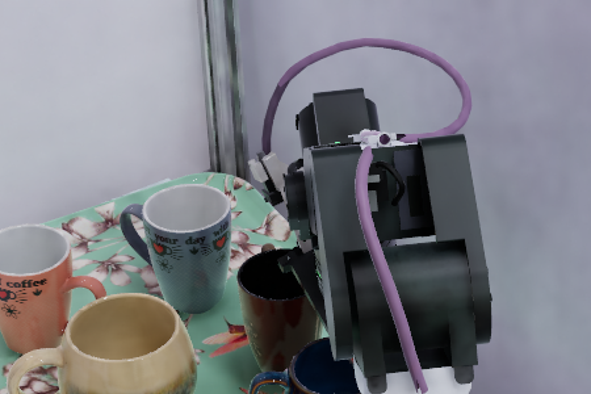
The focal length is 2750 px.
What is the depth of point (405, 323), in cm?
154.1
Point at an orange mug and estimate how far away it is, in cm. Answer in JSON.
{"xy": [41, 317], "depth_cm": 212.7}
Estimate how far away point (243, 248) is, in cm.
227.1
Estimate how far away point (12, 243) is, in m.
2.158
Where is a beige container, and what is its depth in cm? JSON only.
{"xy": [146, 392], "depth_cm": 201.3}
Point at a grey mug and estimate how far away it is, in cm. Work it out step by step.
Location: (177, 223)
Edges: (159, 190), (224, 293)
Apparent size = √((224 - 159)² + (293 - 190)²) = 122 px
Real size ≈ 9.7 cm
Distance = focal length × real size / apparent size = 2750 × 9.7 / 122 = 218.6 cm
